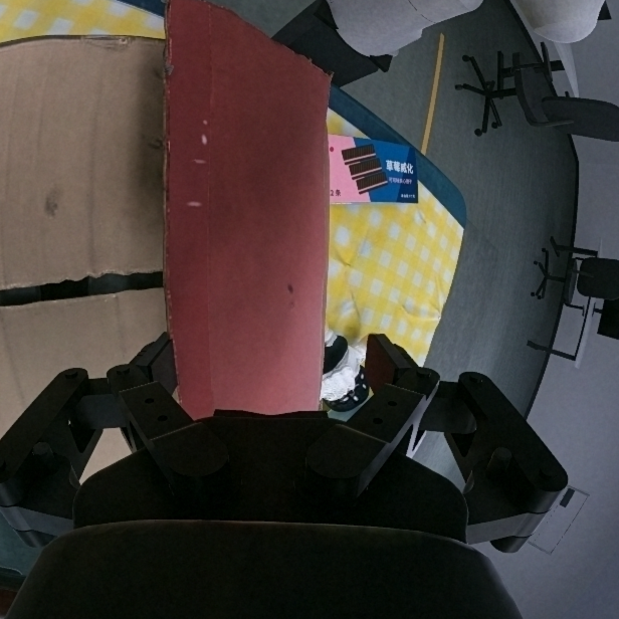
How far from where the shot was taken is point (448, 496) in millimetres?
54

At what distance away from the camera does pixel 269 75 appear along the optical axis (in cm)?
15.2

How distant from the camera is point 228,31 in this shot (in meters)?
0.12

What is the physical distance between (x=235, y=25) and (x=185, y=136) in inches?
3.20

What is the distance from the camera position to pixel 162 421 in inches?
2.59

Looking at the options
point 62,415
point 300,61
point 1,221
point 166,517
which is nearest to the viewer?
point 166,517

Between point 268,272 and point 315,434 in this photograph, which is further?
point 268,272

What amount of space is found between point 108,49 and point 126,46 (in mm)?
12

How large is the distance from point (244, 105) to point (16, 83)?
15.1cm

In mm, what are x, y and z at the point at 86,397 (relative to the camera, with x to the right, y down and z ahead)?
(-72, 30, 86)

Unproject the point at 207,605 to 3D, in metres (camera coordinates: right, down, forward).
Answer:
(-0.007, 0.021, 0.015)

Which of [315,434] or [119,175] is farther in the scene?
[119,175]

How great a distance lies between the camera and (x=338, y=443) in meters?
0.06

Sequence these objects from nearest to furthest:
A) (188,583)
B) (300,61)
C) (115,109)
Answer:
(188,583), (115,109), (300,61)

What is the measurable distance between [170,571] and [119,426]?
0.311 feet

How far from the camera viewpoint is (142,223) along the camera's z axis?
0.573ft

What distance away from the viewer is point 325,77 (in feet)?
0.68

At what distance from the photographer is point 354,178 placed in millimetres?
426

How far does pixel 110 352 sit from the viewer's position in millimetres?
179

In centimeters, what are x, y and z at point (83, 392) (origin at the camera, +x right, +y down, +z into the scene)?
(-7.2, 2.8, 8.5)

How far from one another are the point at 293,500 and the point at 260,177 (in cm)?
14.9

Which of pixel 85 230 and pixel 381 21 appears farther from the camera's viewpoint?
pixel 381 21

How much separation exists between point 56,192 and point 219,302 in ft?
0.40
